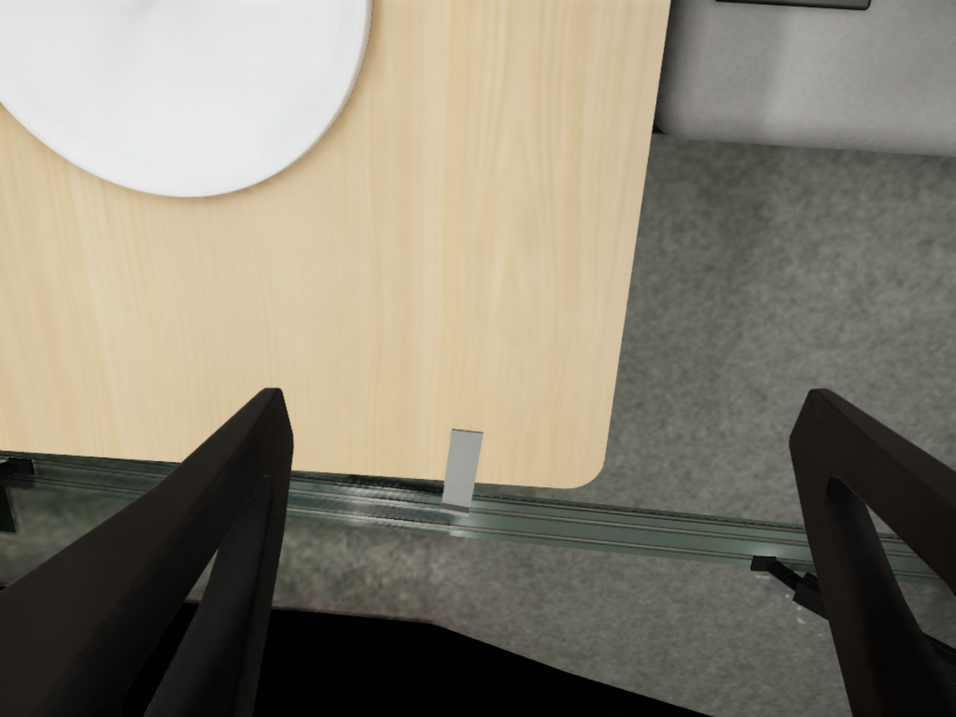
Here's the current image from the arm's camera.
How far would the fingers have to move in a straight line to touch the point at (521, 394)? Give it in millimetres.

320 millimetres

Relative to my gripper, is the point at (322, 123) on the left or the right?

left

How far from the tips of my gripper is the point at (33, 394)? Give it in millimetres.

447 millimetres

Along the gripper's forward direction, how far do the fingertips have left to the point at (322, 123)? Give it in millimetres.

266 millimetres

